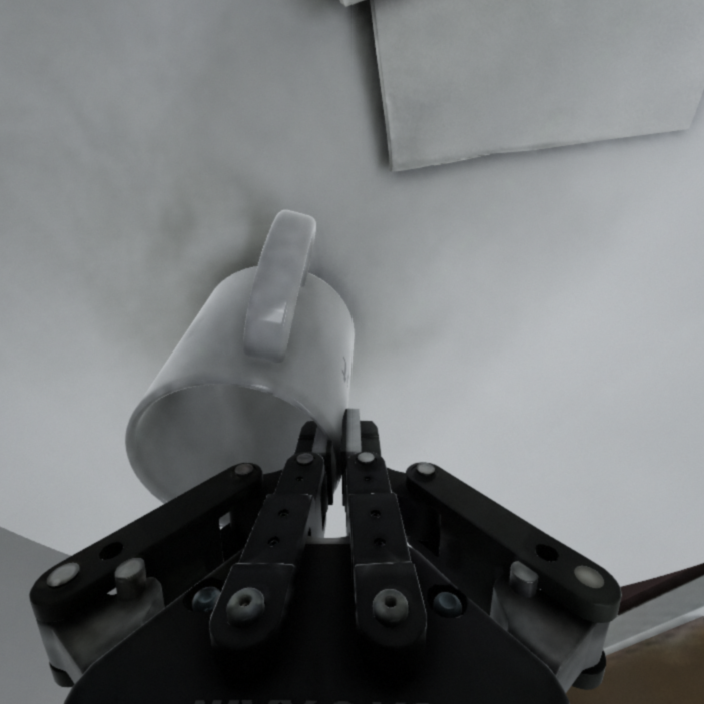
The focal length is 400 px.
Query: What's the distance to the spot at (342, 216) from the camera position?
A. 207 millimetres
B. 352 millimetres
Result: A. 207 millimetres
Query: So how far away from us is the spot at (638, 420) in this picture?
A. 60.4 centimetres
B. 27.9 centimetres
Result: B. 27.9 centimetres
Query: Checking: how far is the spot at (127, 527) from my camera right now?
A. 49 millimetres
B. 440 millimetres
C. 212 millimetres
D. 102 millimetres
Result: D. 102 millimetres
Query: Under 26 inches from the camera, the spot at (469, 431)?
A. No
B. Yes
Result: B. Yes
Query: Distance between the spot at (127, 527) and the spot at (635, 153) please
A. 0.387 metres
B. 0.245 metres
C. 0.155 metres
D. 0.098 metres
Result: B. 0.245 metres
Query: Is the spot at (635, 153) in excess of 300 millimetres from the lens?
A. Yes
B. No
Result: B. No
